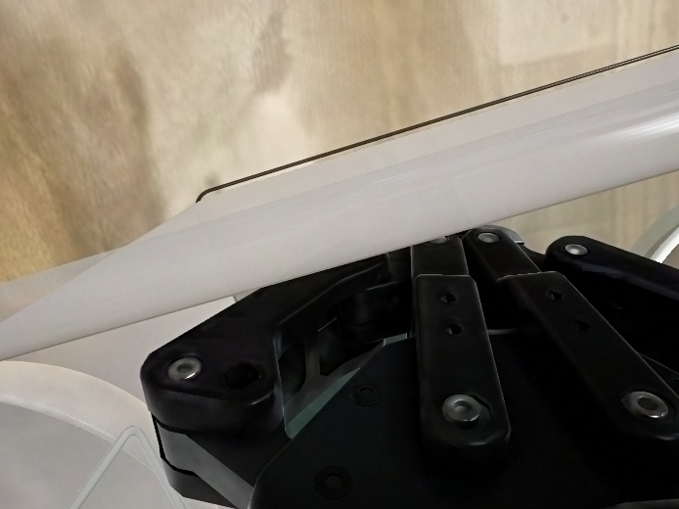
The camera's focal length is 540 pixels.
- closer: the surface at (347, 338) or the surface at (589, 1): The surface at (347, 338).
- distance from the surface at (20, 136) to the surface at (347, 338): 12.2 cm.
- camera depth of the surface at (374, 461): 7.4 cm.
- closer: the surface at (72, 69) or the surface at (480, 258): The surface at (480, 258).
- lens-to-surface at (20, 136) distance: 16.6 cm.
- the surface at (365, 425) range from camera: 7.9 cm.
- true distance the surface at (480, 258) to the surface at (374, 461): 5.7 cm.
